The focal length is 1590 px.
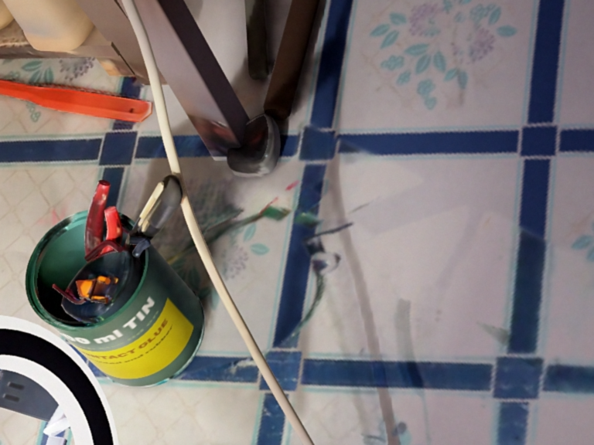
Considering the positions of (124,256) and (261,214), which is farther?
(261,214)

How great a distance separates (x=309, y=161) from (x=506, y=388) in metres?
0.329

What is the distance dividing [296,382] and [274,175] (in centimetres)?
23.3

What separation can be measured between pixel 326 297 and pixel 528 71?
308 millimetres

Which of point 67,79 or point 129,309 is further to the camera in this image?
point 67,79

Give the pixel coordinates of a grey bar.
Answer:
(254, 25)

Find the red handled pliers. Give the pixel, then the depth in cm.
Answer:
[97, 236], 148.4 cm

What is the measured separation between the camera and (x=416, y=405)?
1470mm

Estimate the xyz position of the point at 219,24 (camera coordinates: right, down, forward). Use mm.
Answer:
(-85, -218, 1743)

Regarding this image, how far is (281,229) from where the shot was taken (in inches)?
62.99

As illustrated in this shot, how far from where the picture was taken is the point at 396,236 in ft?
5.107

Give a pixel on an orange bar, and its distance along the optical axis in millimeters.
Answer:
(36,95), 1771 millimeters

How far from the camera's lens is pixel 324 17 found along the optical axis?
1.704 meters

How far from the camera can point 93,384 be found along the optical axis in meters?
1.181

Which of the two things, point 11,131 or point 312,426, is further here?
point 11,131

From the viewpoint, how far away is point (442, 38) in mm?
1646

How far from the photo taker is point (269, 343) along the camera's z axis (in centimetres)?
154.6

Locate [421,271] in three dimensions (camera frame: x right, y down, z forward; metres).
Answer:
(0.120, 0.047, 1.531)

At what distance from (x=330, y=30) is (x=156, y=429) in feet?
1.532

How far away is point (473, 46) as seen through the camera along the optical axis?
1.629 m
